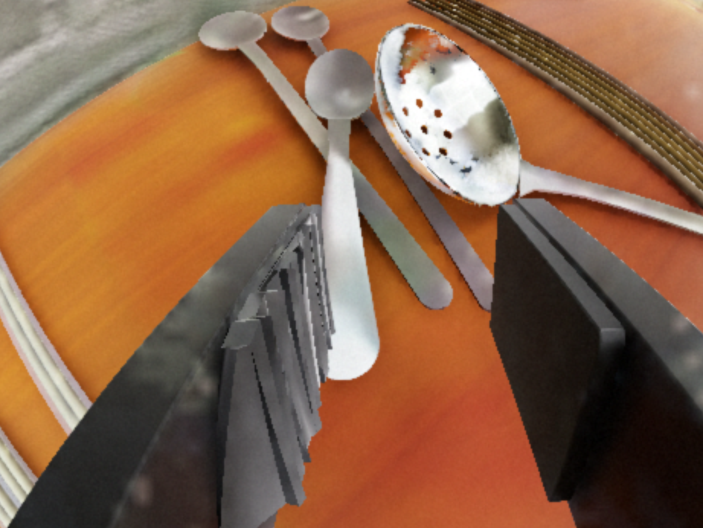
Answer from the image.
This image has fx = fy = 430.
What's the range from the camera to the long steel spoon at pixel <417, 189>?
5.9 inches

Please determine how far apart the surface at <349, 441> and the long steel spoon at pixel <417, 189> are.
3.5 inches

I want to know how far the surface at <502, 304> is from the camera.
2.9 inches

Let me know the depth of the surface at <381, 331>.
4.9 inches

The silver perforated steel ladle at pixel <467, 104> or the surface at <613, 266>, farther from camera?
the silver perforated steel ladle at pixel <467, 104>

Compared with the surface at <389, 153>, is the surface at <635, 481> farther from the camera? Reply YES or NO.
NO

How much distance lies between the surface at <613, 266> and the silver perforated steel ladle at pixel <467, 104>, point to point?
5.3 inches

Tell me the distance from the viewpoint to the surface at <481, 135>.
6.4 inches

